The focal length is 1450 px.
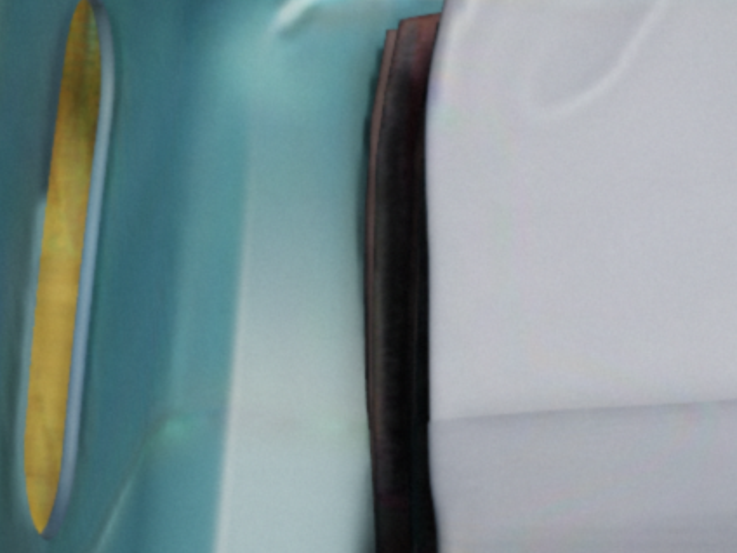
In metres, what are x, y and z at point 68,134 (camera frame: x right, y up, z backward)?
(-0.060, 0.028, -0.294)

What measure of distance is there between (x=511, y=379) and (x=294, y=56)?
0.321 feet

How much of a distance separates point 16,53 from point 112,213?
0.167 ft

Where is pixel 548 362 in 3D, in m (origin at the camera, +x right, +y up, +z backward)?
(0.029, -0.014, -0.232)

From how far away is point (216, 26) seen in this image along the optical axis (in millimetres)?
293

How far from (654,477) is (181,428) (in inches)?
3.77

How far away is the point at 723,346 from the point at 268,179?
0.10 m

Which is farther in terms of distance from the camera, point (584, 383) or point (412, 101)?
point (412, 101)

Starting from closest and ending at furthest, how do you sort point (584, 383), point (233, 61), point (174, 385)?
point (584, 383) → point (174, 385) → point (233, 61)

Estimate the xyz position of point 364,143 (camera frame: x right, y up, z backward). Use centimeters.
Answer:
(-0.1, 2.7, -29.4)

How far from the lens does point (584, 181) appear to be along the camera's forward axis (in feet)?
0.77

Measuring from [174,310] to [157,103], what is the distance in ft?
0.13

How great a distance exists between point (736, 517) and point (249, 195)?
12.3 cm

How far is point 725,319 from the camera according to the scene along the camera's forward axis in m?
0.23

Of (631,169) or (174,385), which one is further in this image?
(174,385)

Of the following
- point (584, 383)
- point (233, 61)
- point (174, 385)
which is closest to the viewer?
point (584, 383)

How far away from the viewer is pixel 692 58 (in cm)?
23.8

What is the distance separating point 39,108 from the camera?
0.20 m

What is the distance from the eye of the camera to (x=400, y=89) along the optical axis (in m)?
0.28

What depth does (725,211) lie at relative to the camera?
23.4 centimetres

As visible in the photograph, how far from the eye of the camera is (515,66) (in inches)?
9.33

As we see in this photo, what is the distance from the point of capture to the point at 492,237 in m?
0.23
